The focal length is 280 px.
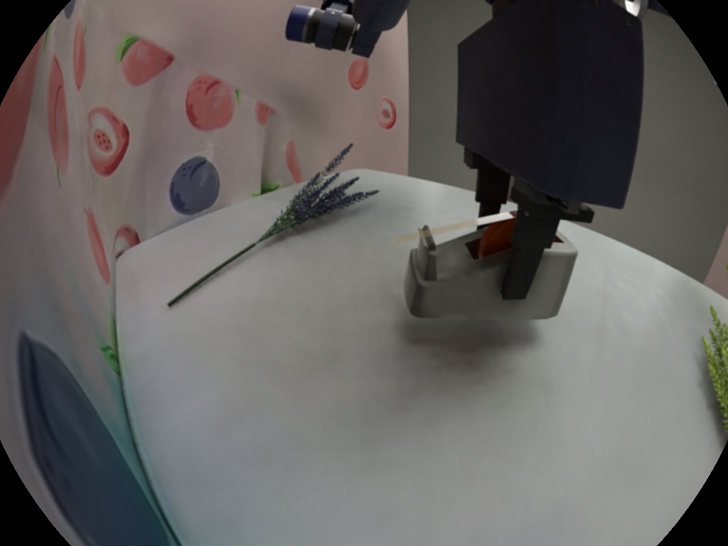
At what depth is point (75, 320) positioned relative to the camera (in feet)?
0.33

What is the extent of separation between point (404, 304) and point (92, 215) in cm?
39.1

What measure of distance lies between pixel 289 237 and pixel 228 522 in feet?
1.04

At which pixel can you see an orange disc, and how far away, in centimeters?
[494,237], 16.3 centimeters

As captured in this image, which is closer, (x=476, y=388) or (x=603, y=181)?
(x=603, y=181)

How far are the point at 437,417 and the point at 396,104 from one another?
0.88 metres

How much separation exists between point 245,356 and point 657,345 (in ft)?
1.24

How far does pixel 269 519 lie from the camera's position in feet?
0.30

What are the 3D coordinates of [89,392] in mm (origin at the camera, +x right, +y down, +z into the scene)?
(-147, 64, 84)

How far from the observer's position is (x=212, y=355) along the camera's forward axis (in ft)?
0.61

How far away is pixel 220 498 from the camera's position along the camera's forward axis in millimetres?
98

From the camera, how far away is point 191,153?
40.1 cm

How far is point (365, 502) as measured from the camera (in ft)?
0.34

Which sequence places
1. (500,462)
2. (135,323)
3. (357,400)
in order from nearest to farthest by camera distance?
1. (500,462)
2. (357,400)
3. (135,323)

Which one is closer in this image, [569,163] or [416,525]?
[569,163]

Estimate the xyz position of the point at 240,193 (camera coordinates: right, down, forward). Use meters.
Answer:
(-0.253, -0.162, 0.511)

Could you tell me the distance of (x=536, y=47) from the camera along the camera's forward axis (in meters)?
0.06

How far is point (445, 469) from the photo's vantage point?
116 mm
